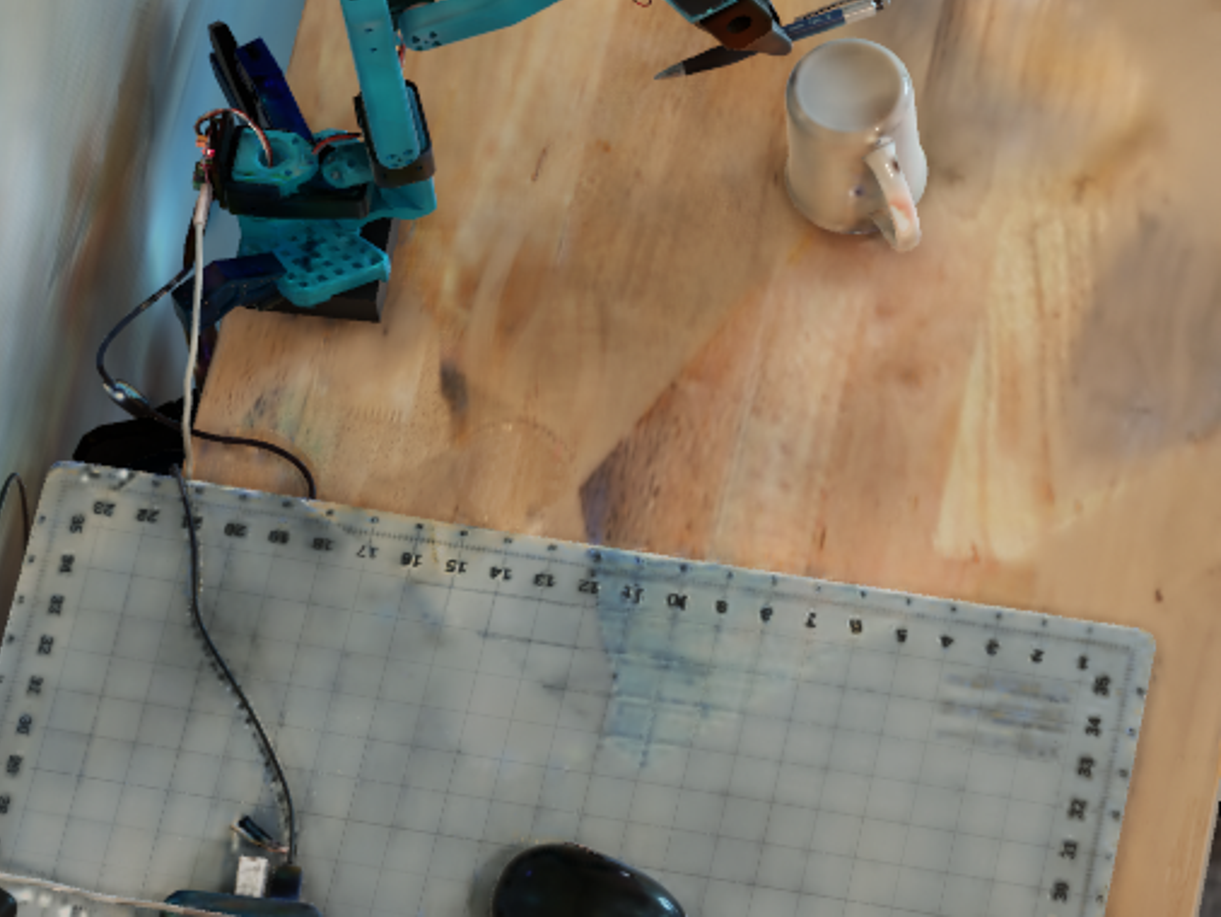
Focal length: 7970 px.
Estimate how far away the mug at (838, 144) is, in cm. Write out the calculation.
Real size: about 7.4 cm
Edge pixels: (789, 144), (919, 144)
Size in the image = 919 - 789 = 130 px
Distance from the camera = focal length * real size / size in the image = 7970 * 7.4 / 130 = 453.7 cm
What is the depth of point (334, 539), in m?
4.48
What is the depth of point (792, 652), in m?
4.41
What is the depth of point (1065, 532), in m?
4.43
